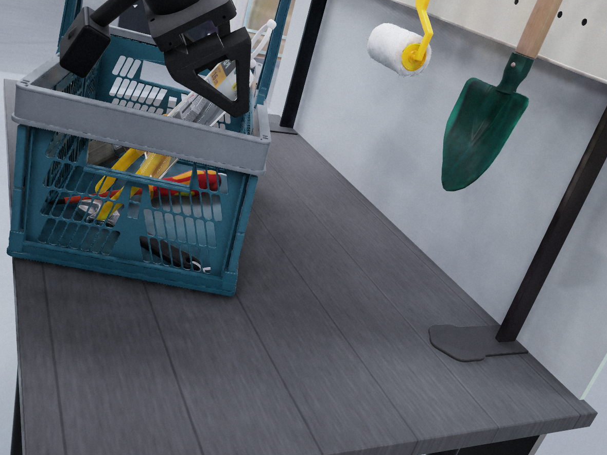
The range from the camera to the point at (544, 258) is 56.9 cm.
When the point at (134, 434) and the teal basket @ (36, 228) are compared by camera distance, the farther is the teal basket @ (36, 228).
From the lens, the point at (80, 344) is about 45.2 cm away.
